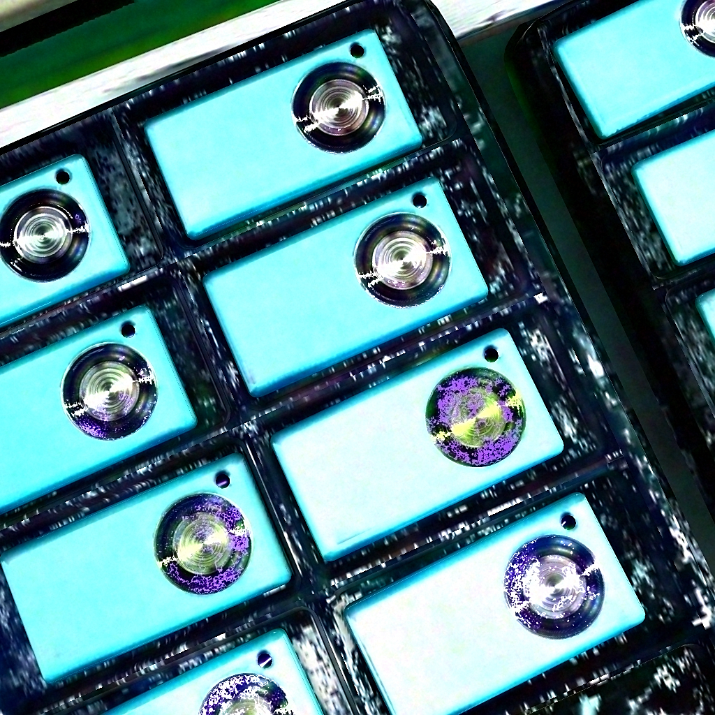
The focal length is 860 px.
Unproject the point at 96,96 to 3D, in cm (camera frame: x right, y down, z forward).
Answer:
(-13.0, -13.1, 43.0)

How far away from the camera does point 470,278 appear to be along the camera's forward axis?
0.35 m

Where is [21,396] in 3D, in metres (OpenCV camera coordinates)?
(-0.135, 0.016, 0.347)

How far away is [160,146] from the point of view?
0.36 metres

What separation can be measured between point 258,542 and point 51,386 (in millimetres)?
105

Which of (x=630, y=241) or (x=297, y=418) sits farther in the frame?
(x=630, y=241)

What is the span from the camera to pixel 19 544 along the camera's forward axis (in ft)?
1.13

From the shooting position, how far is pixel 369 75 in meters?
0.36

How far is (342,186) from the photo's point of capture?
349 mm

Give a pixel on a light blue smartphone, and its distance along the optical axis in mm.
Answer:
(65, 414), 346 mm

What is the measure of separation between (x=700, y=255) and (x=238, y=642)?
276mm

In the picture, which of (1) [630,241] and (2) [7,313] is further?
(1) [630,241]

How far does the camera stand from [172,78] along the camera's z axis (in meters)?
0.36

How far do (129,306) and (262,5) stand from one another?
19.2 cm

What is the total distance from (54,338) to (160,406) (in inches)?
2.18

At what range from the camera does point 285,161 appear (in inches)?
13.94

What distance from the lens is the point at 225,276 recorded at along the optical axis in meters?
0.35

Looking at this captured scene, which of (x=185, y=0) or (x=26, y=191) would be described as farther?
(x=185, y=0)
